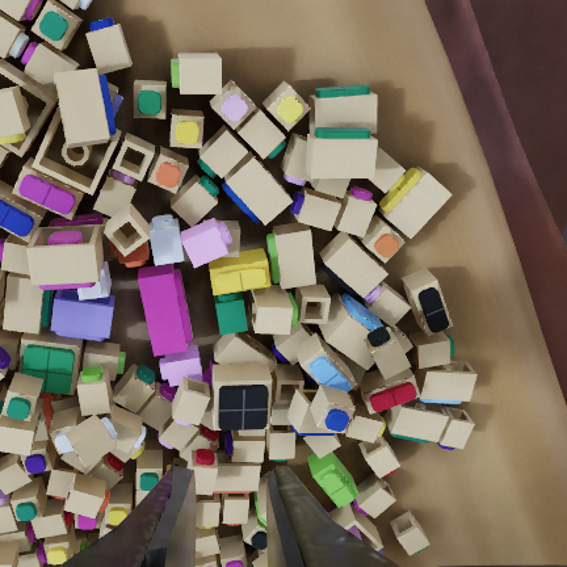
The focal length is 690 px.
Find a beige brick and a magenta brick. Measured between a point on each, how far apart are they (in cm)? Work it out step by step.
Beige brick: pixel (322, 155), depth ~ 16.8 cm
Magenta brick: pixel (163, 277), depth ~ 18.5 cm
Offset across the image ~ 5.0 cm
Depth offset = 18.5 - 16.8 = 1.7 cm
Distance = sqrt(offset across the image**2 + depth offset**2) = sqrt(5.0**2 + 1.7**2) = 5.3 cm
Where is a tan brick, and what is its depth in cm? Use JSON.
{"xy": [108, 33], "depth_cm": 16.0}
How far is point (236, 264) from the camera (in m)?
0.185
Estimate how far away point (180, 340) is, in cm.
19.3
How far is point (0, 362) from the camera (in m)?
0.183
